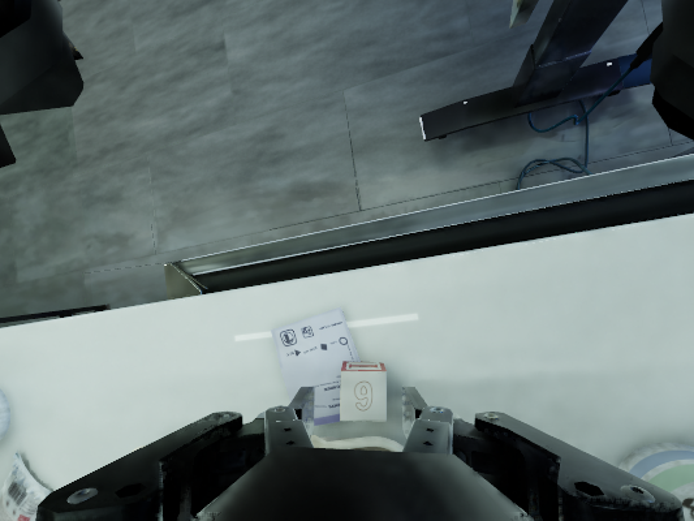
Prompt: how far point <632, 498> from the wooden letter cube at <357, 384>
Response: Straight line: 14.2 centimeters.

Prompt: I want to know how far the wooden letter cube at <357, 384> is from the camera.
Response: Looks like 19.3 centimeters.

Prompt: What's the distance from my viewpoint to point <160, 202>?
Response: About 138.3 centimeters.

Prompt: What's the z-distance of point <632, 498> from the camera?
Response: Somewhere near 6.5 centimeters.

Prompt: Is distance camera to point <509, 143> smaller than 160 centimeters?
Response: Yep

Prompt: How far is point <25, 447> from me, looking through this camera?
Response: Its depth is about 32.2 centimeters.

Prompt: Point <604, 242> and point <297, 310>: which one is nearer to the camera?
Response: I'd say point <604, 242>.

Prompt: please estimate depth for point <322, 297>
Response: Close to 23.2 centimeters.

